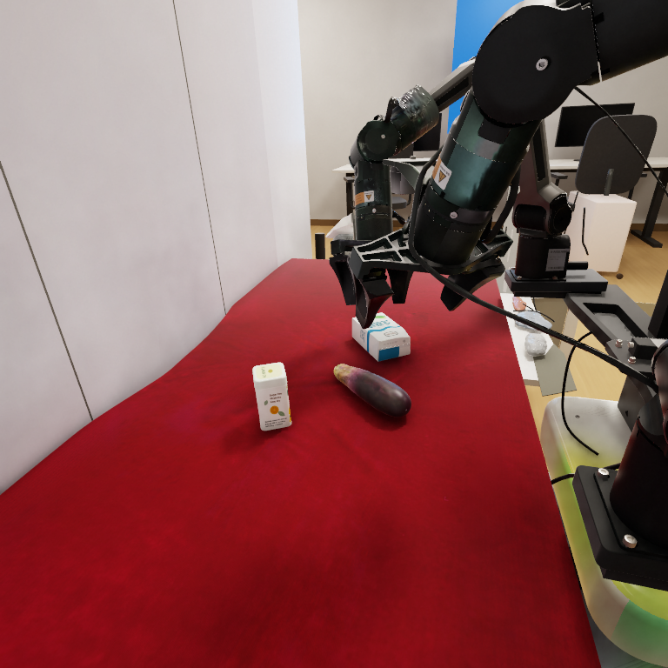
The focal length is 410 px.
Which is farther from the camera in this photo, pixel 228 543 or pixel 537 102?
pixel 228 543

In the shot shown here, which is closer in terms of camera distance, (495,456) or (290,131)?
(495,456)

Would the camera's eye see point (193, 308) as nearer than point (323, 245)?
Yes

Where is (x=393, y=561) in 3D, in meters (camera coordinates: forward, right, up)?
(0.382, 0.056, -0.212)

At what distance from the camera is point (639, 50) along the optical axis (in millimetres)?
217

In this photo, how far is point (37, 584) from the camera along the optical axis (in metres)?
0.376

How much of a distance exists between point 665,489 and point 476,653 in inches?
7.34

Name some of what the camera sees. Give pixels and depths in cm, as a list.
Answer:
- eggplant [398,407]: 54.5 cm

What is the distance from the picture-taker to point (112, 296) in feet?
2.034

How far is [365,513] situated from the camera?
430 mm

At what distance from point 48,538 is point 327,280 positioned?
0.812m

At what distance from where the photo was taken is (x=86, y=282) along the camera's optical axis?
57.2 centimetres

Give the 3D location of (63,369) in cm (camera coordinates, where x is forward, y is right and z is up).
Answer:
(54.7, -36.2, -4.7)

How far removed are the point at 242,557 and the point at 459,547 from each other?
20.8 centimetres

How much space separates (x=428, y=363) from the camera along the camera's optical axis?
2.283ft

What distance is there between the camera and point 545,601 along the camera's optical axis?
34.4 cm

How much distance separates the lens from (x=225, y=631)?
0.334 m

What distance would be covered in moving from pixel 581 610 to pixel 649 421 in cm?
16.8
